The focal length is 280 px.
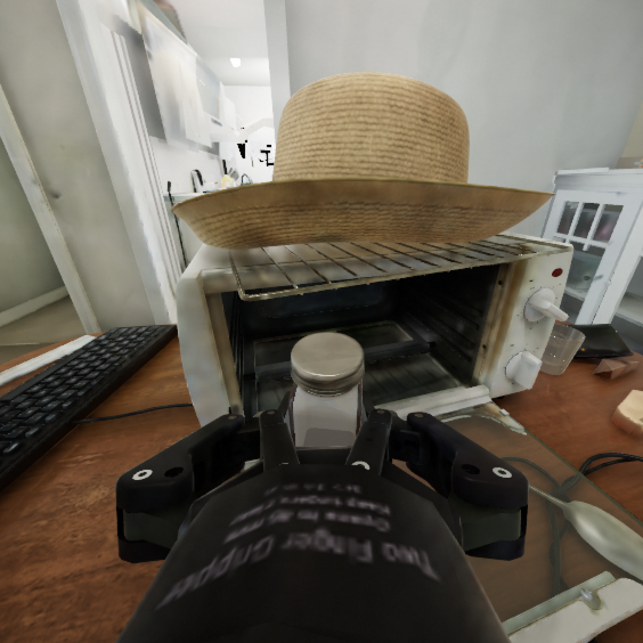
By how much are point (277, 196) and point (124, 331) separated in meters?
0.502

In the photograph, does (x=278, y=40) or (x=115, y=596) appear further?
(x=278, y=40)

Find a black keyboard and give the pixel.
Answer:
(59,403)

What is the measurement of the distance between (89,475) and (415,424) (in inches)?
12.83

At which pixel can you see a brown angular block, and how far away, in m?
(610, 368), 0.363 m

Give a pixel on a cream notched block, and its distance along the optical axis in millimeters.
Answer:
[633,416], 295 millimeters

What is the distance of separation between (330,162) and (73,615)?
13.52 inches

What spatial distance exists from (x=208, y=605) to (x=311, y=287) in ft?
0.401

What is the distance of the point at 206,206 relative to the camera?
165 mm

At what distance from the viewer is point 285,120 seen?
0.638ft

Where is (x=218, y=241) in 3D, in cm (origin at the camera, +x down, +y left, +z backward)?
(-5.9, 7.4, -19.9)

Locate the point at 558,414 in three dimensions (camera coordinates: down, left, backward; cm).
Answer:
(11.1, -28.6, -32.7)

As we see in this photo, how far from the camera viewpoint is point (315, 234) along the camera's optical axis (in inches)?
6.62

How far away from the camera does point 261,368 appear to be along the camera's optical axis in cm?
34.8

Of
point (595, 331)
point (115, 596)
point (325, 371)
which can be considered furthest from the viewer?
point (595, 331)

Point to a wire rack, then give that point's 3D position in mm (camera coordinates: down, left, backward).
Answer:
[357, 282], at (-23, -21, -155)

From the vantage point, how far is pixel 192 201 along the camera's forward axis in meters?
0.166

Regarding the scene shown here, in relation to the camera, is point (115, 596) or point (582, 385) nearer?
point (115, 596)

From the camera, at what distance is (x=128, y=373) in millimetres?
411

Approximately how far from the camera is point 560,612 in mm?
155

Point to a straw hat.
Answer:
(389, 173)

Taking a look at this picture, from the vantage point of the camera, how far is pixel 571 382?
14.78 inches
